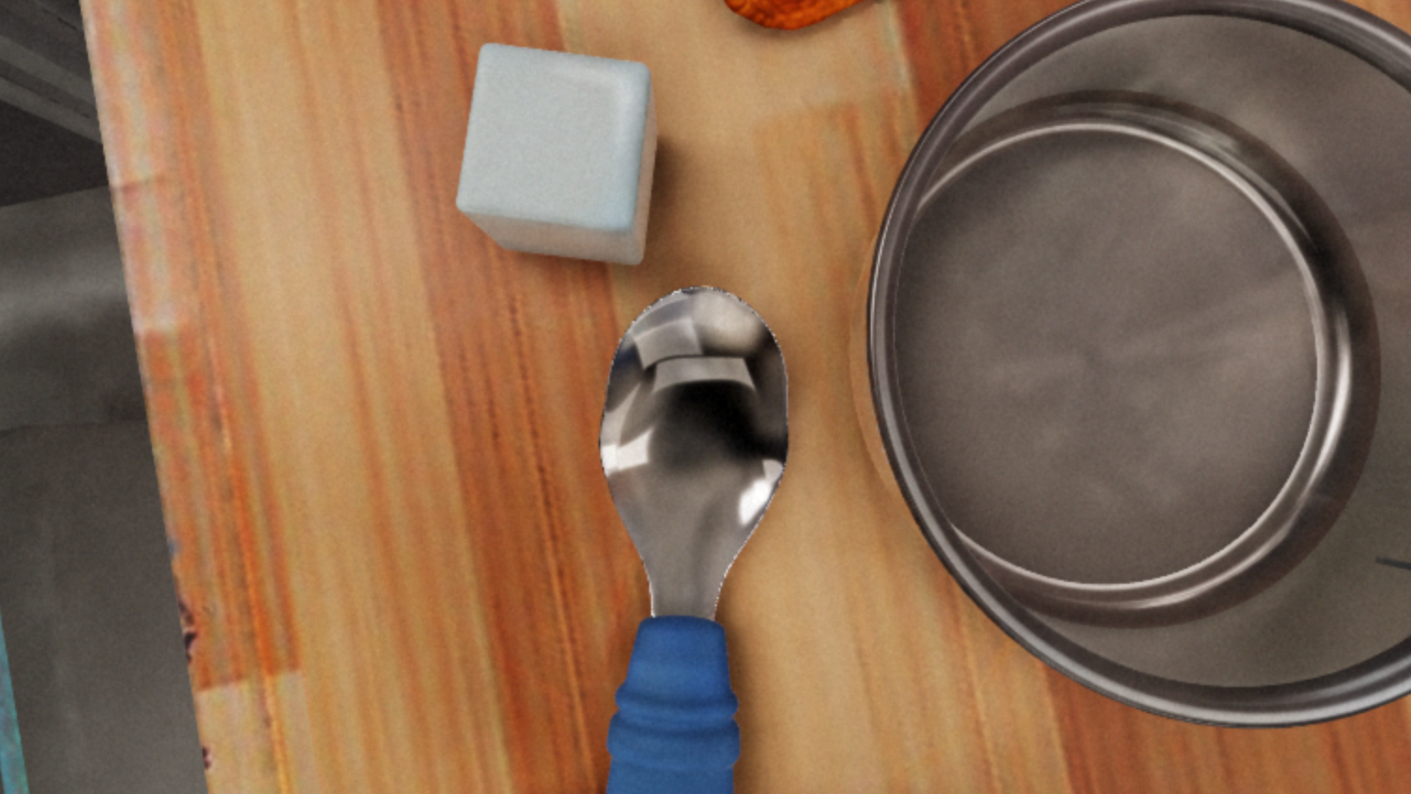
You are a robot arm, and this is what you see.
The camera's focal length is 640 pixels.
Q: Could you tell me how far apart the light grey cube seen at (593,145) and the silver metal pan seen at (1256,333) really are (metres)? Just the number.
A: 0.118
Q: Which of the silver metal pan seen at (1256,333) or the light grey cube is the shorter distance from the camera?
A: light grey cube
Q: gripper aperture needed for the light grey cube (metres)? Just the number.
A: 0.028
